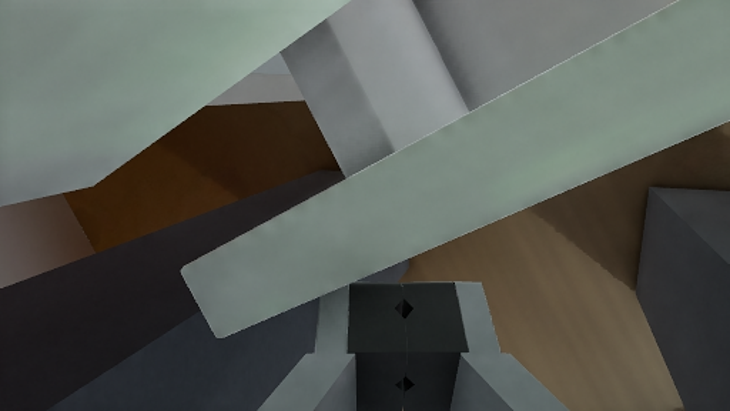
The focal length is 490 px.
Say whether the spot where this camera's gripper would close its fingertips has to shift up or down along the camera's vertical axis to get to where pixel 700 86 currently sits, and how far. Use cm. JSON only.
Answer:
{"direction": "up", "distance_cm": 3.1}

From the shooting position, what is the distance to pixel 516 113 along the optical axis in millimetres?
59

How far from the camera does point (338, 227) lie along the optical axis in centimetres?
7.1

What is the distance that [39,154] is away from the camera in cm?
5.3

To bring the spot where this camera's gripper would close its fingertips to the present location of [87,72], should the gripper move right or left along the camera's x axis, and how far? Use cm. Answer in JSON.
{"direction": "left", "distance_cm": 3.0}

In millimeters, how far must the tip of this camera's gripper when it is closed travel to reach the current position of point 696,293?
402

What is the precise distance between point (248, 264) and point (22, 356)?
214 mm

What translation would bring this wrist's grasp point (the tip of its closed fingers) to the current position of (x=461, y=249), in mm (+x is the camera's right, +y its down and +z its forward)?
(131, 44, 601)

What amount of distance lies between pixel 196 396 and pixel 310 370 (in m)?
0.235

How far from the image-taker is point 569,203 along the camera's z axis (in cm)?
63.3

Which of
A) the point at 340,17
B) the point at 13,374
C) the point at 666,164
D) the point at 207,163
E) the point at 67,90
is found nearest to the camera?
the point at 67,90

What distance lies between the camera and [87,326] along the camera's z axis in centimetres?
25.5

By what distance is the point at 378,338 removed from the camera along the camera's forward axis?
7.7 centimetres

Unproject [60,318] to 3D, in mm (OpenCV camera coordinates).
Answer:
(-165, 61, 264)

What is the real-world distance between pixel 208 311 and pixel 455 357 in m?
0.042

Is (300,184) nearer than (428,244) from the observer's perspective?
No

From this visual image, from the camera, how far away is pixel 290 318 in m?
0.375

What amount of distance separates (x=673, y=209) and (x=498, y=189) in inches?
20.26

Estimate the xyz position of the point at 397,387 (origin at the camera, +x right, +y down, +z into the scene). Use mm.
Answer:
(5, 30, 81)

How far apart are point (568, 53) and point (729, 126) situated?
0.528 m

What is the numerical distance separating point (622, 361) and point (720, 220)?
0.290m

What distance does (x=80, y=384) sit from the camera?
0.671 feet

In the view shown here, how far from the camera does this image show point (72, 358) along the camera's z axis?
0.736ft

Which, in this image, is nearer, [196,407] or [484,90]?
[484,90]

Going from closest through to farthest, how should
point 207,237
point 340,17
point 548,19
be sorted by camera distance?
1. point 340,17
2. point 548,19
3. point 207,237

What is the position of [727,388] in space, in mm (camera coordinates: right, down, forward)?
(240, 121, 321)

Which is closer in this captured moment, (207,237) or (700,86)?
(700,86)
